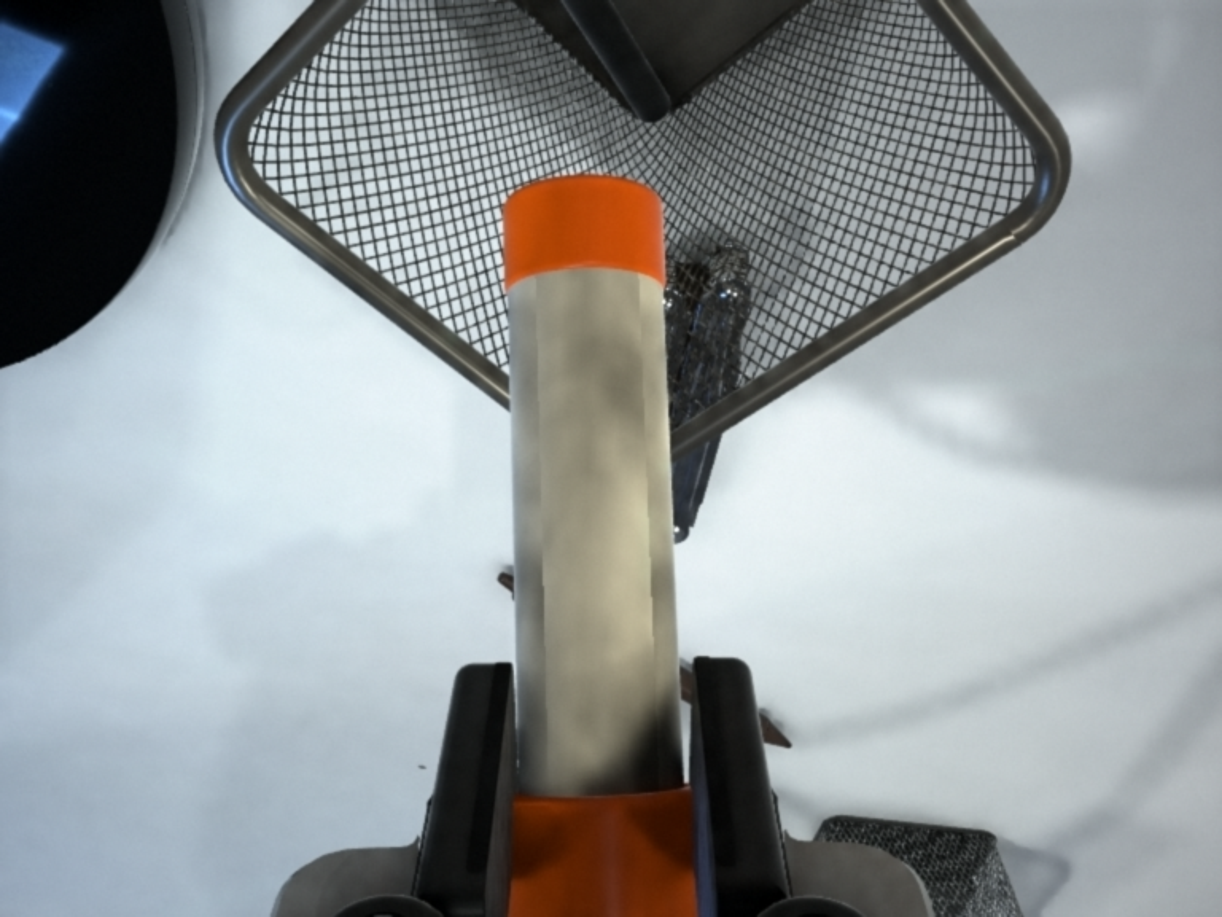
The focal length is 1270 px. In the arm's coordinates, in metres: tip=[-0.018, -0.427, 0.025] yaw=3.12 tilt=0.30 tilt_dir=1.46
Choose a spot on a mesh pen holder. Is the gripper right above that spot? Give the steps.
Mesh pen holder: at (667, 40)
Going straight down, the gripper lands at: (608, 596)
Gap right in the picture ≈ 0.009 m
Gap up in the picture ≈ -0.002 m
Picture right, in the arm's axes = (cos(yaw), sin(yaw)) = (cos(3.12), sin(3.12)) = (-1.000, 0.022)
Picture up, in the arm's axes = (-sin(yaw), cos(yaw)) = (-0.022, -1.000)
Move = gap right × picture right + gap up × picture up = 0.009 × (-1.000, 0.022) + (-0.002) × (-0.022, -1.000) = (-0.009, 0.002) m
Target = tip + move = (-0.018, -0.427) + (-0.009, 0.002) = (-0.027, -0.425) m
Length of the move = √((-0.009)² + 0.002²) = 0.009 m
Lined up (within 0.02 m)? 0.009 < 0.02, so yes
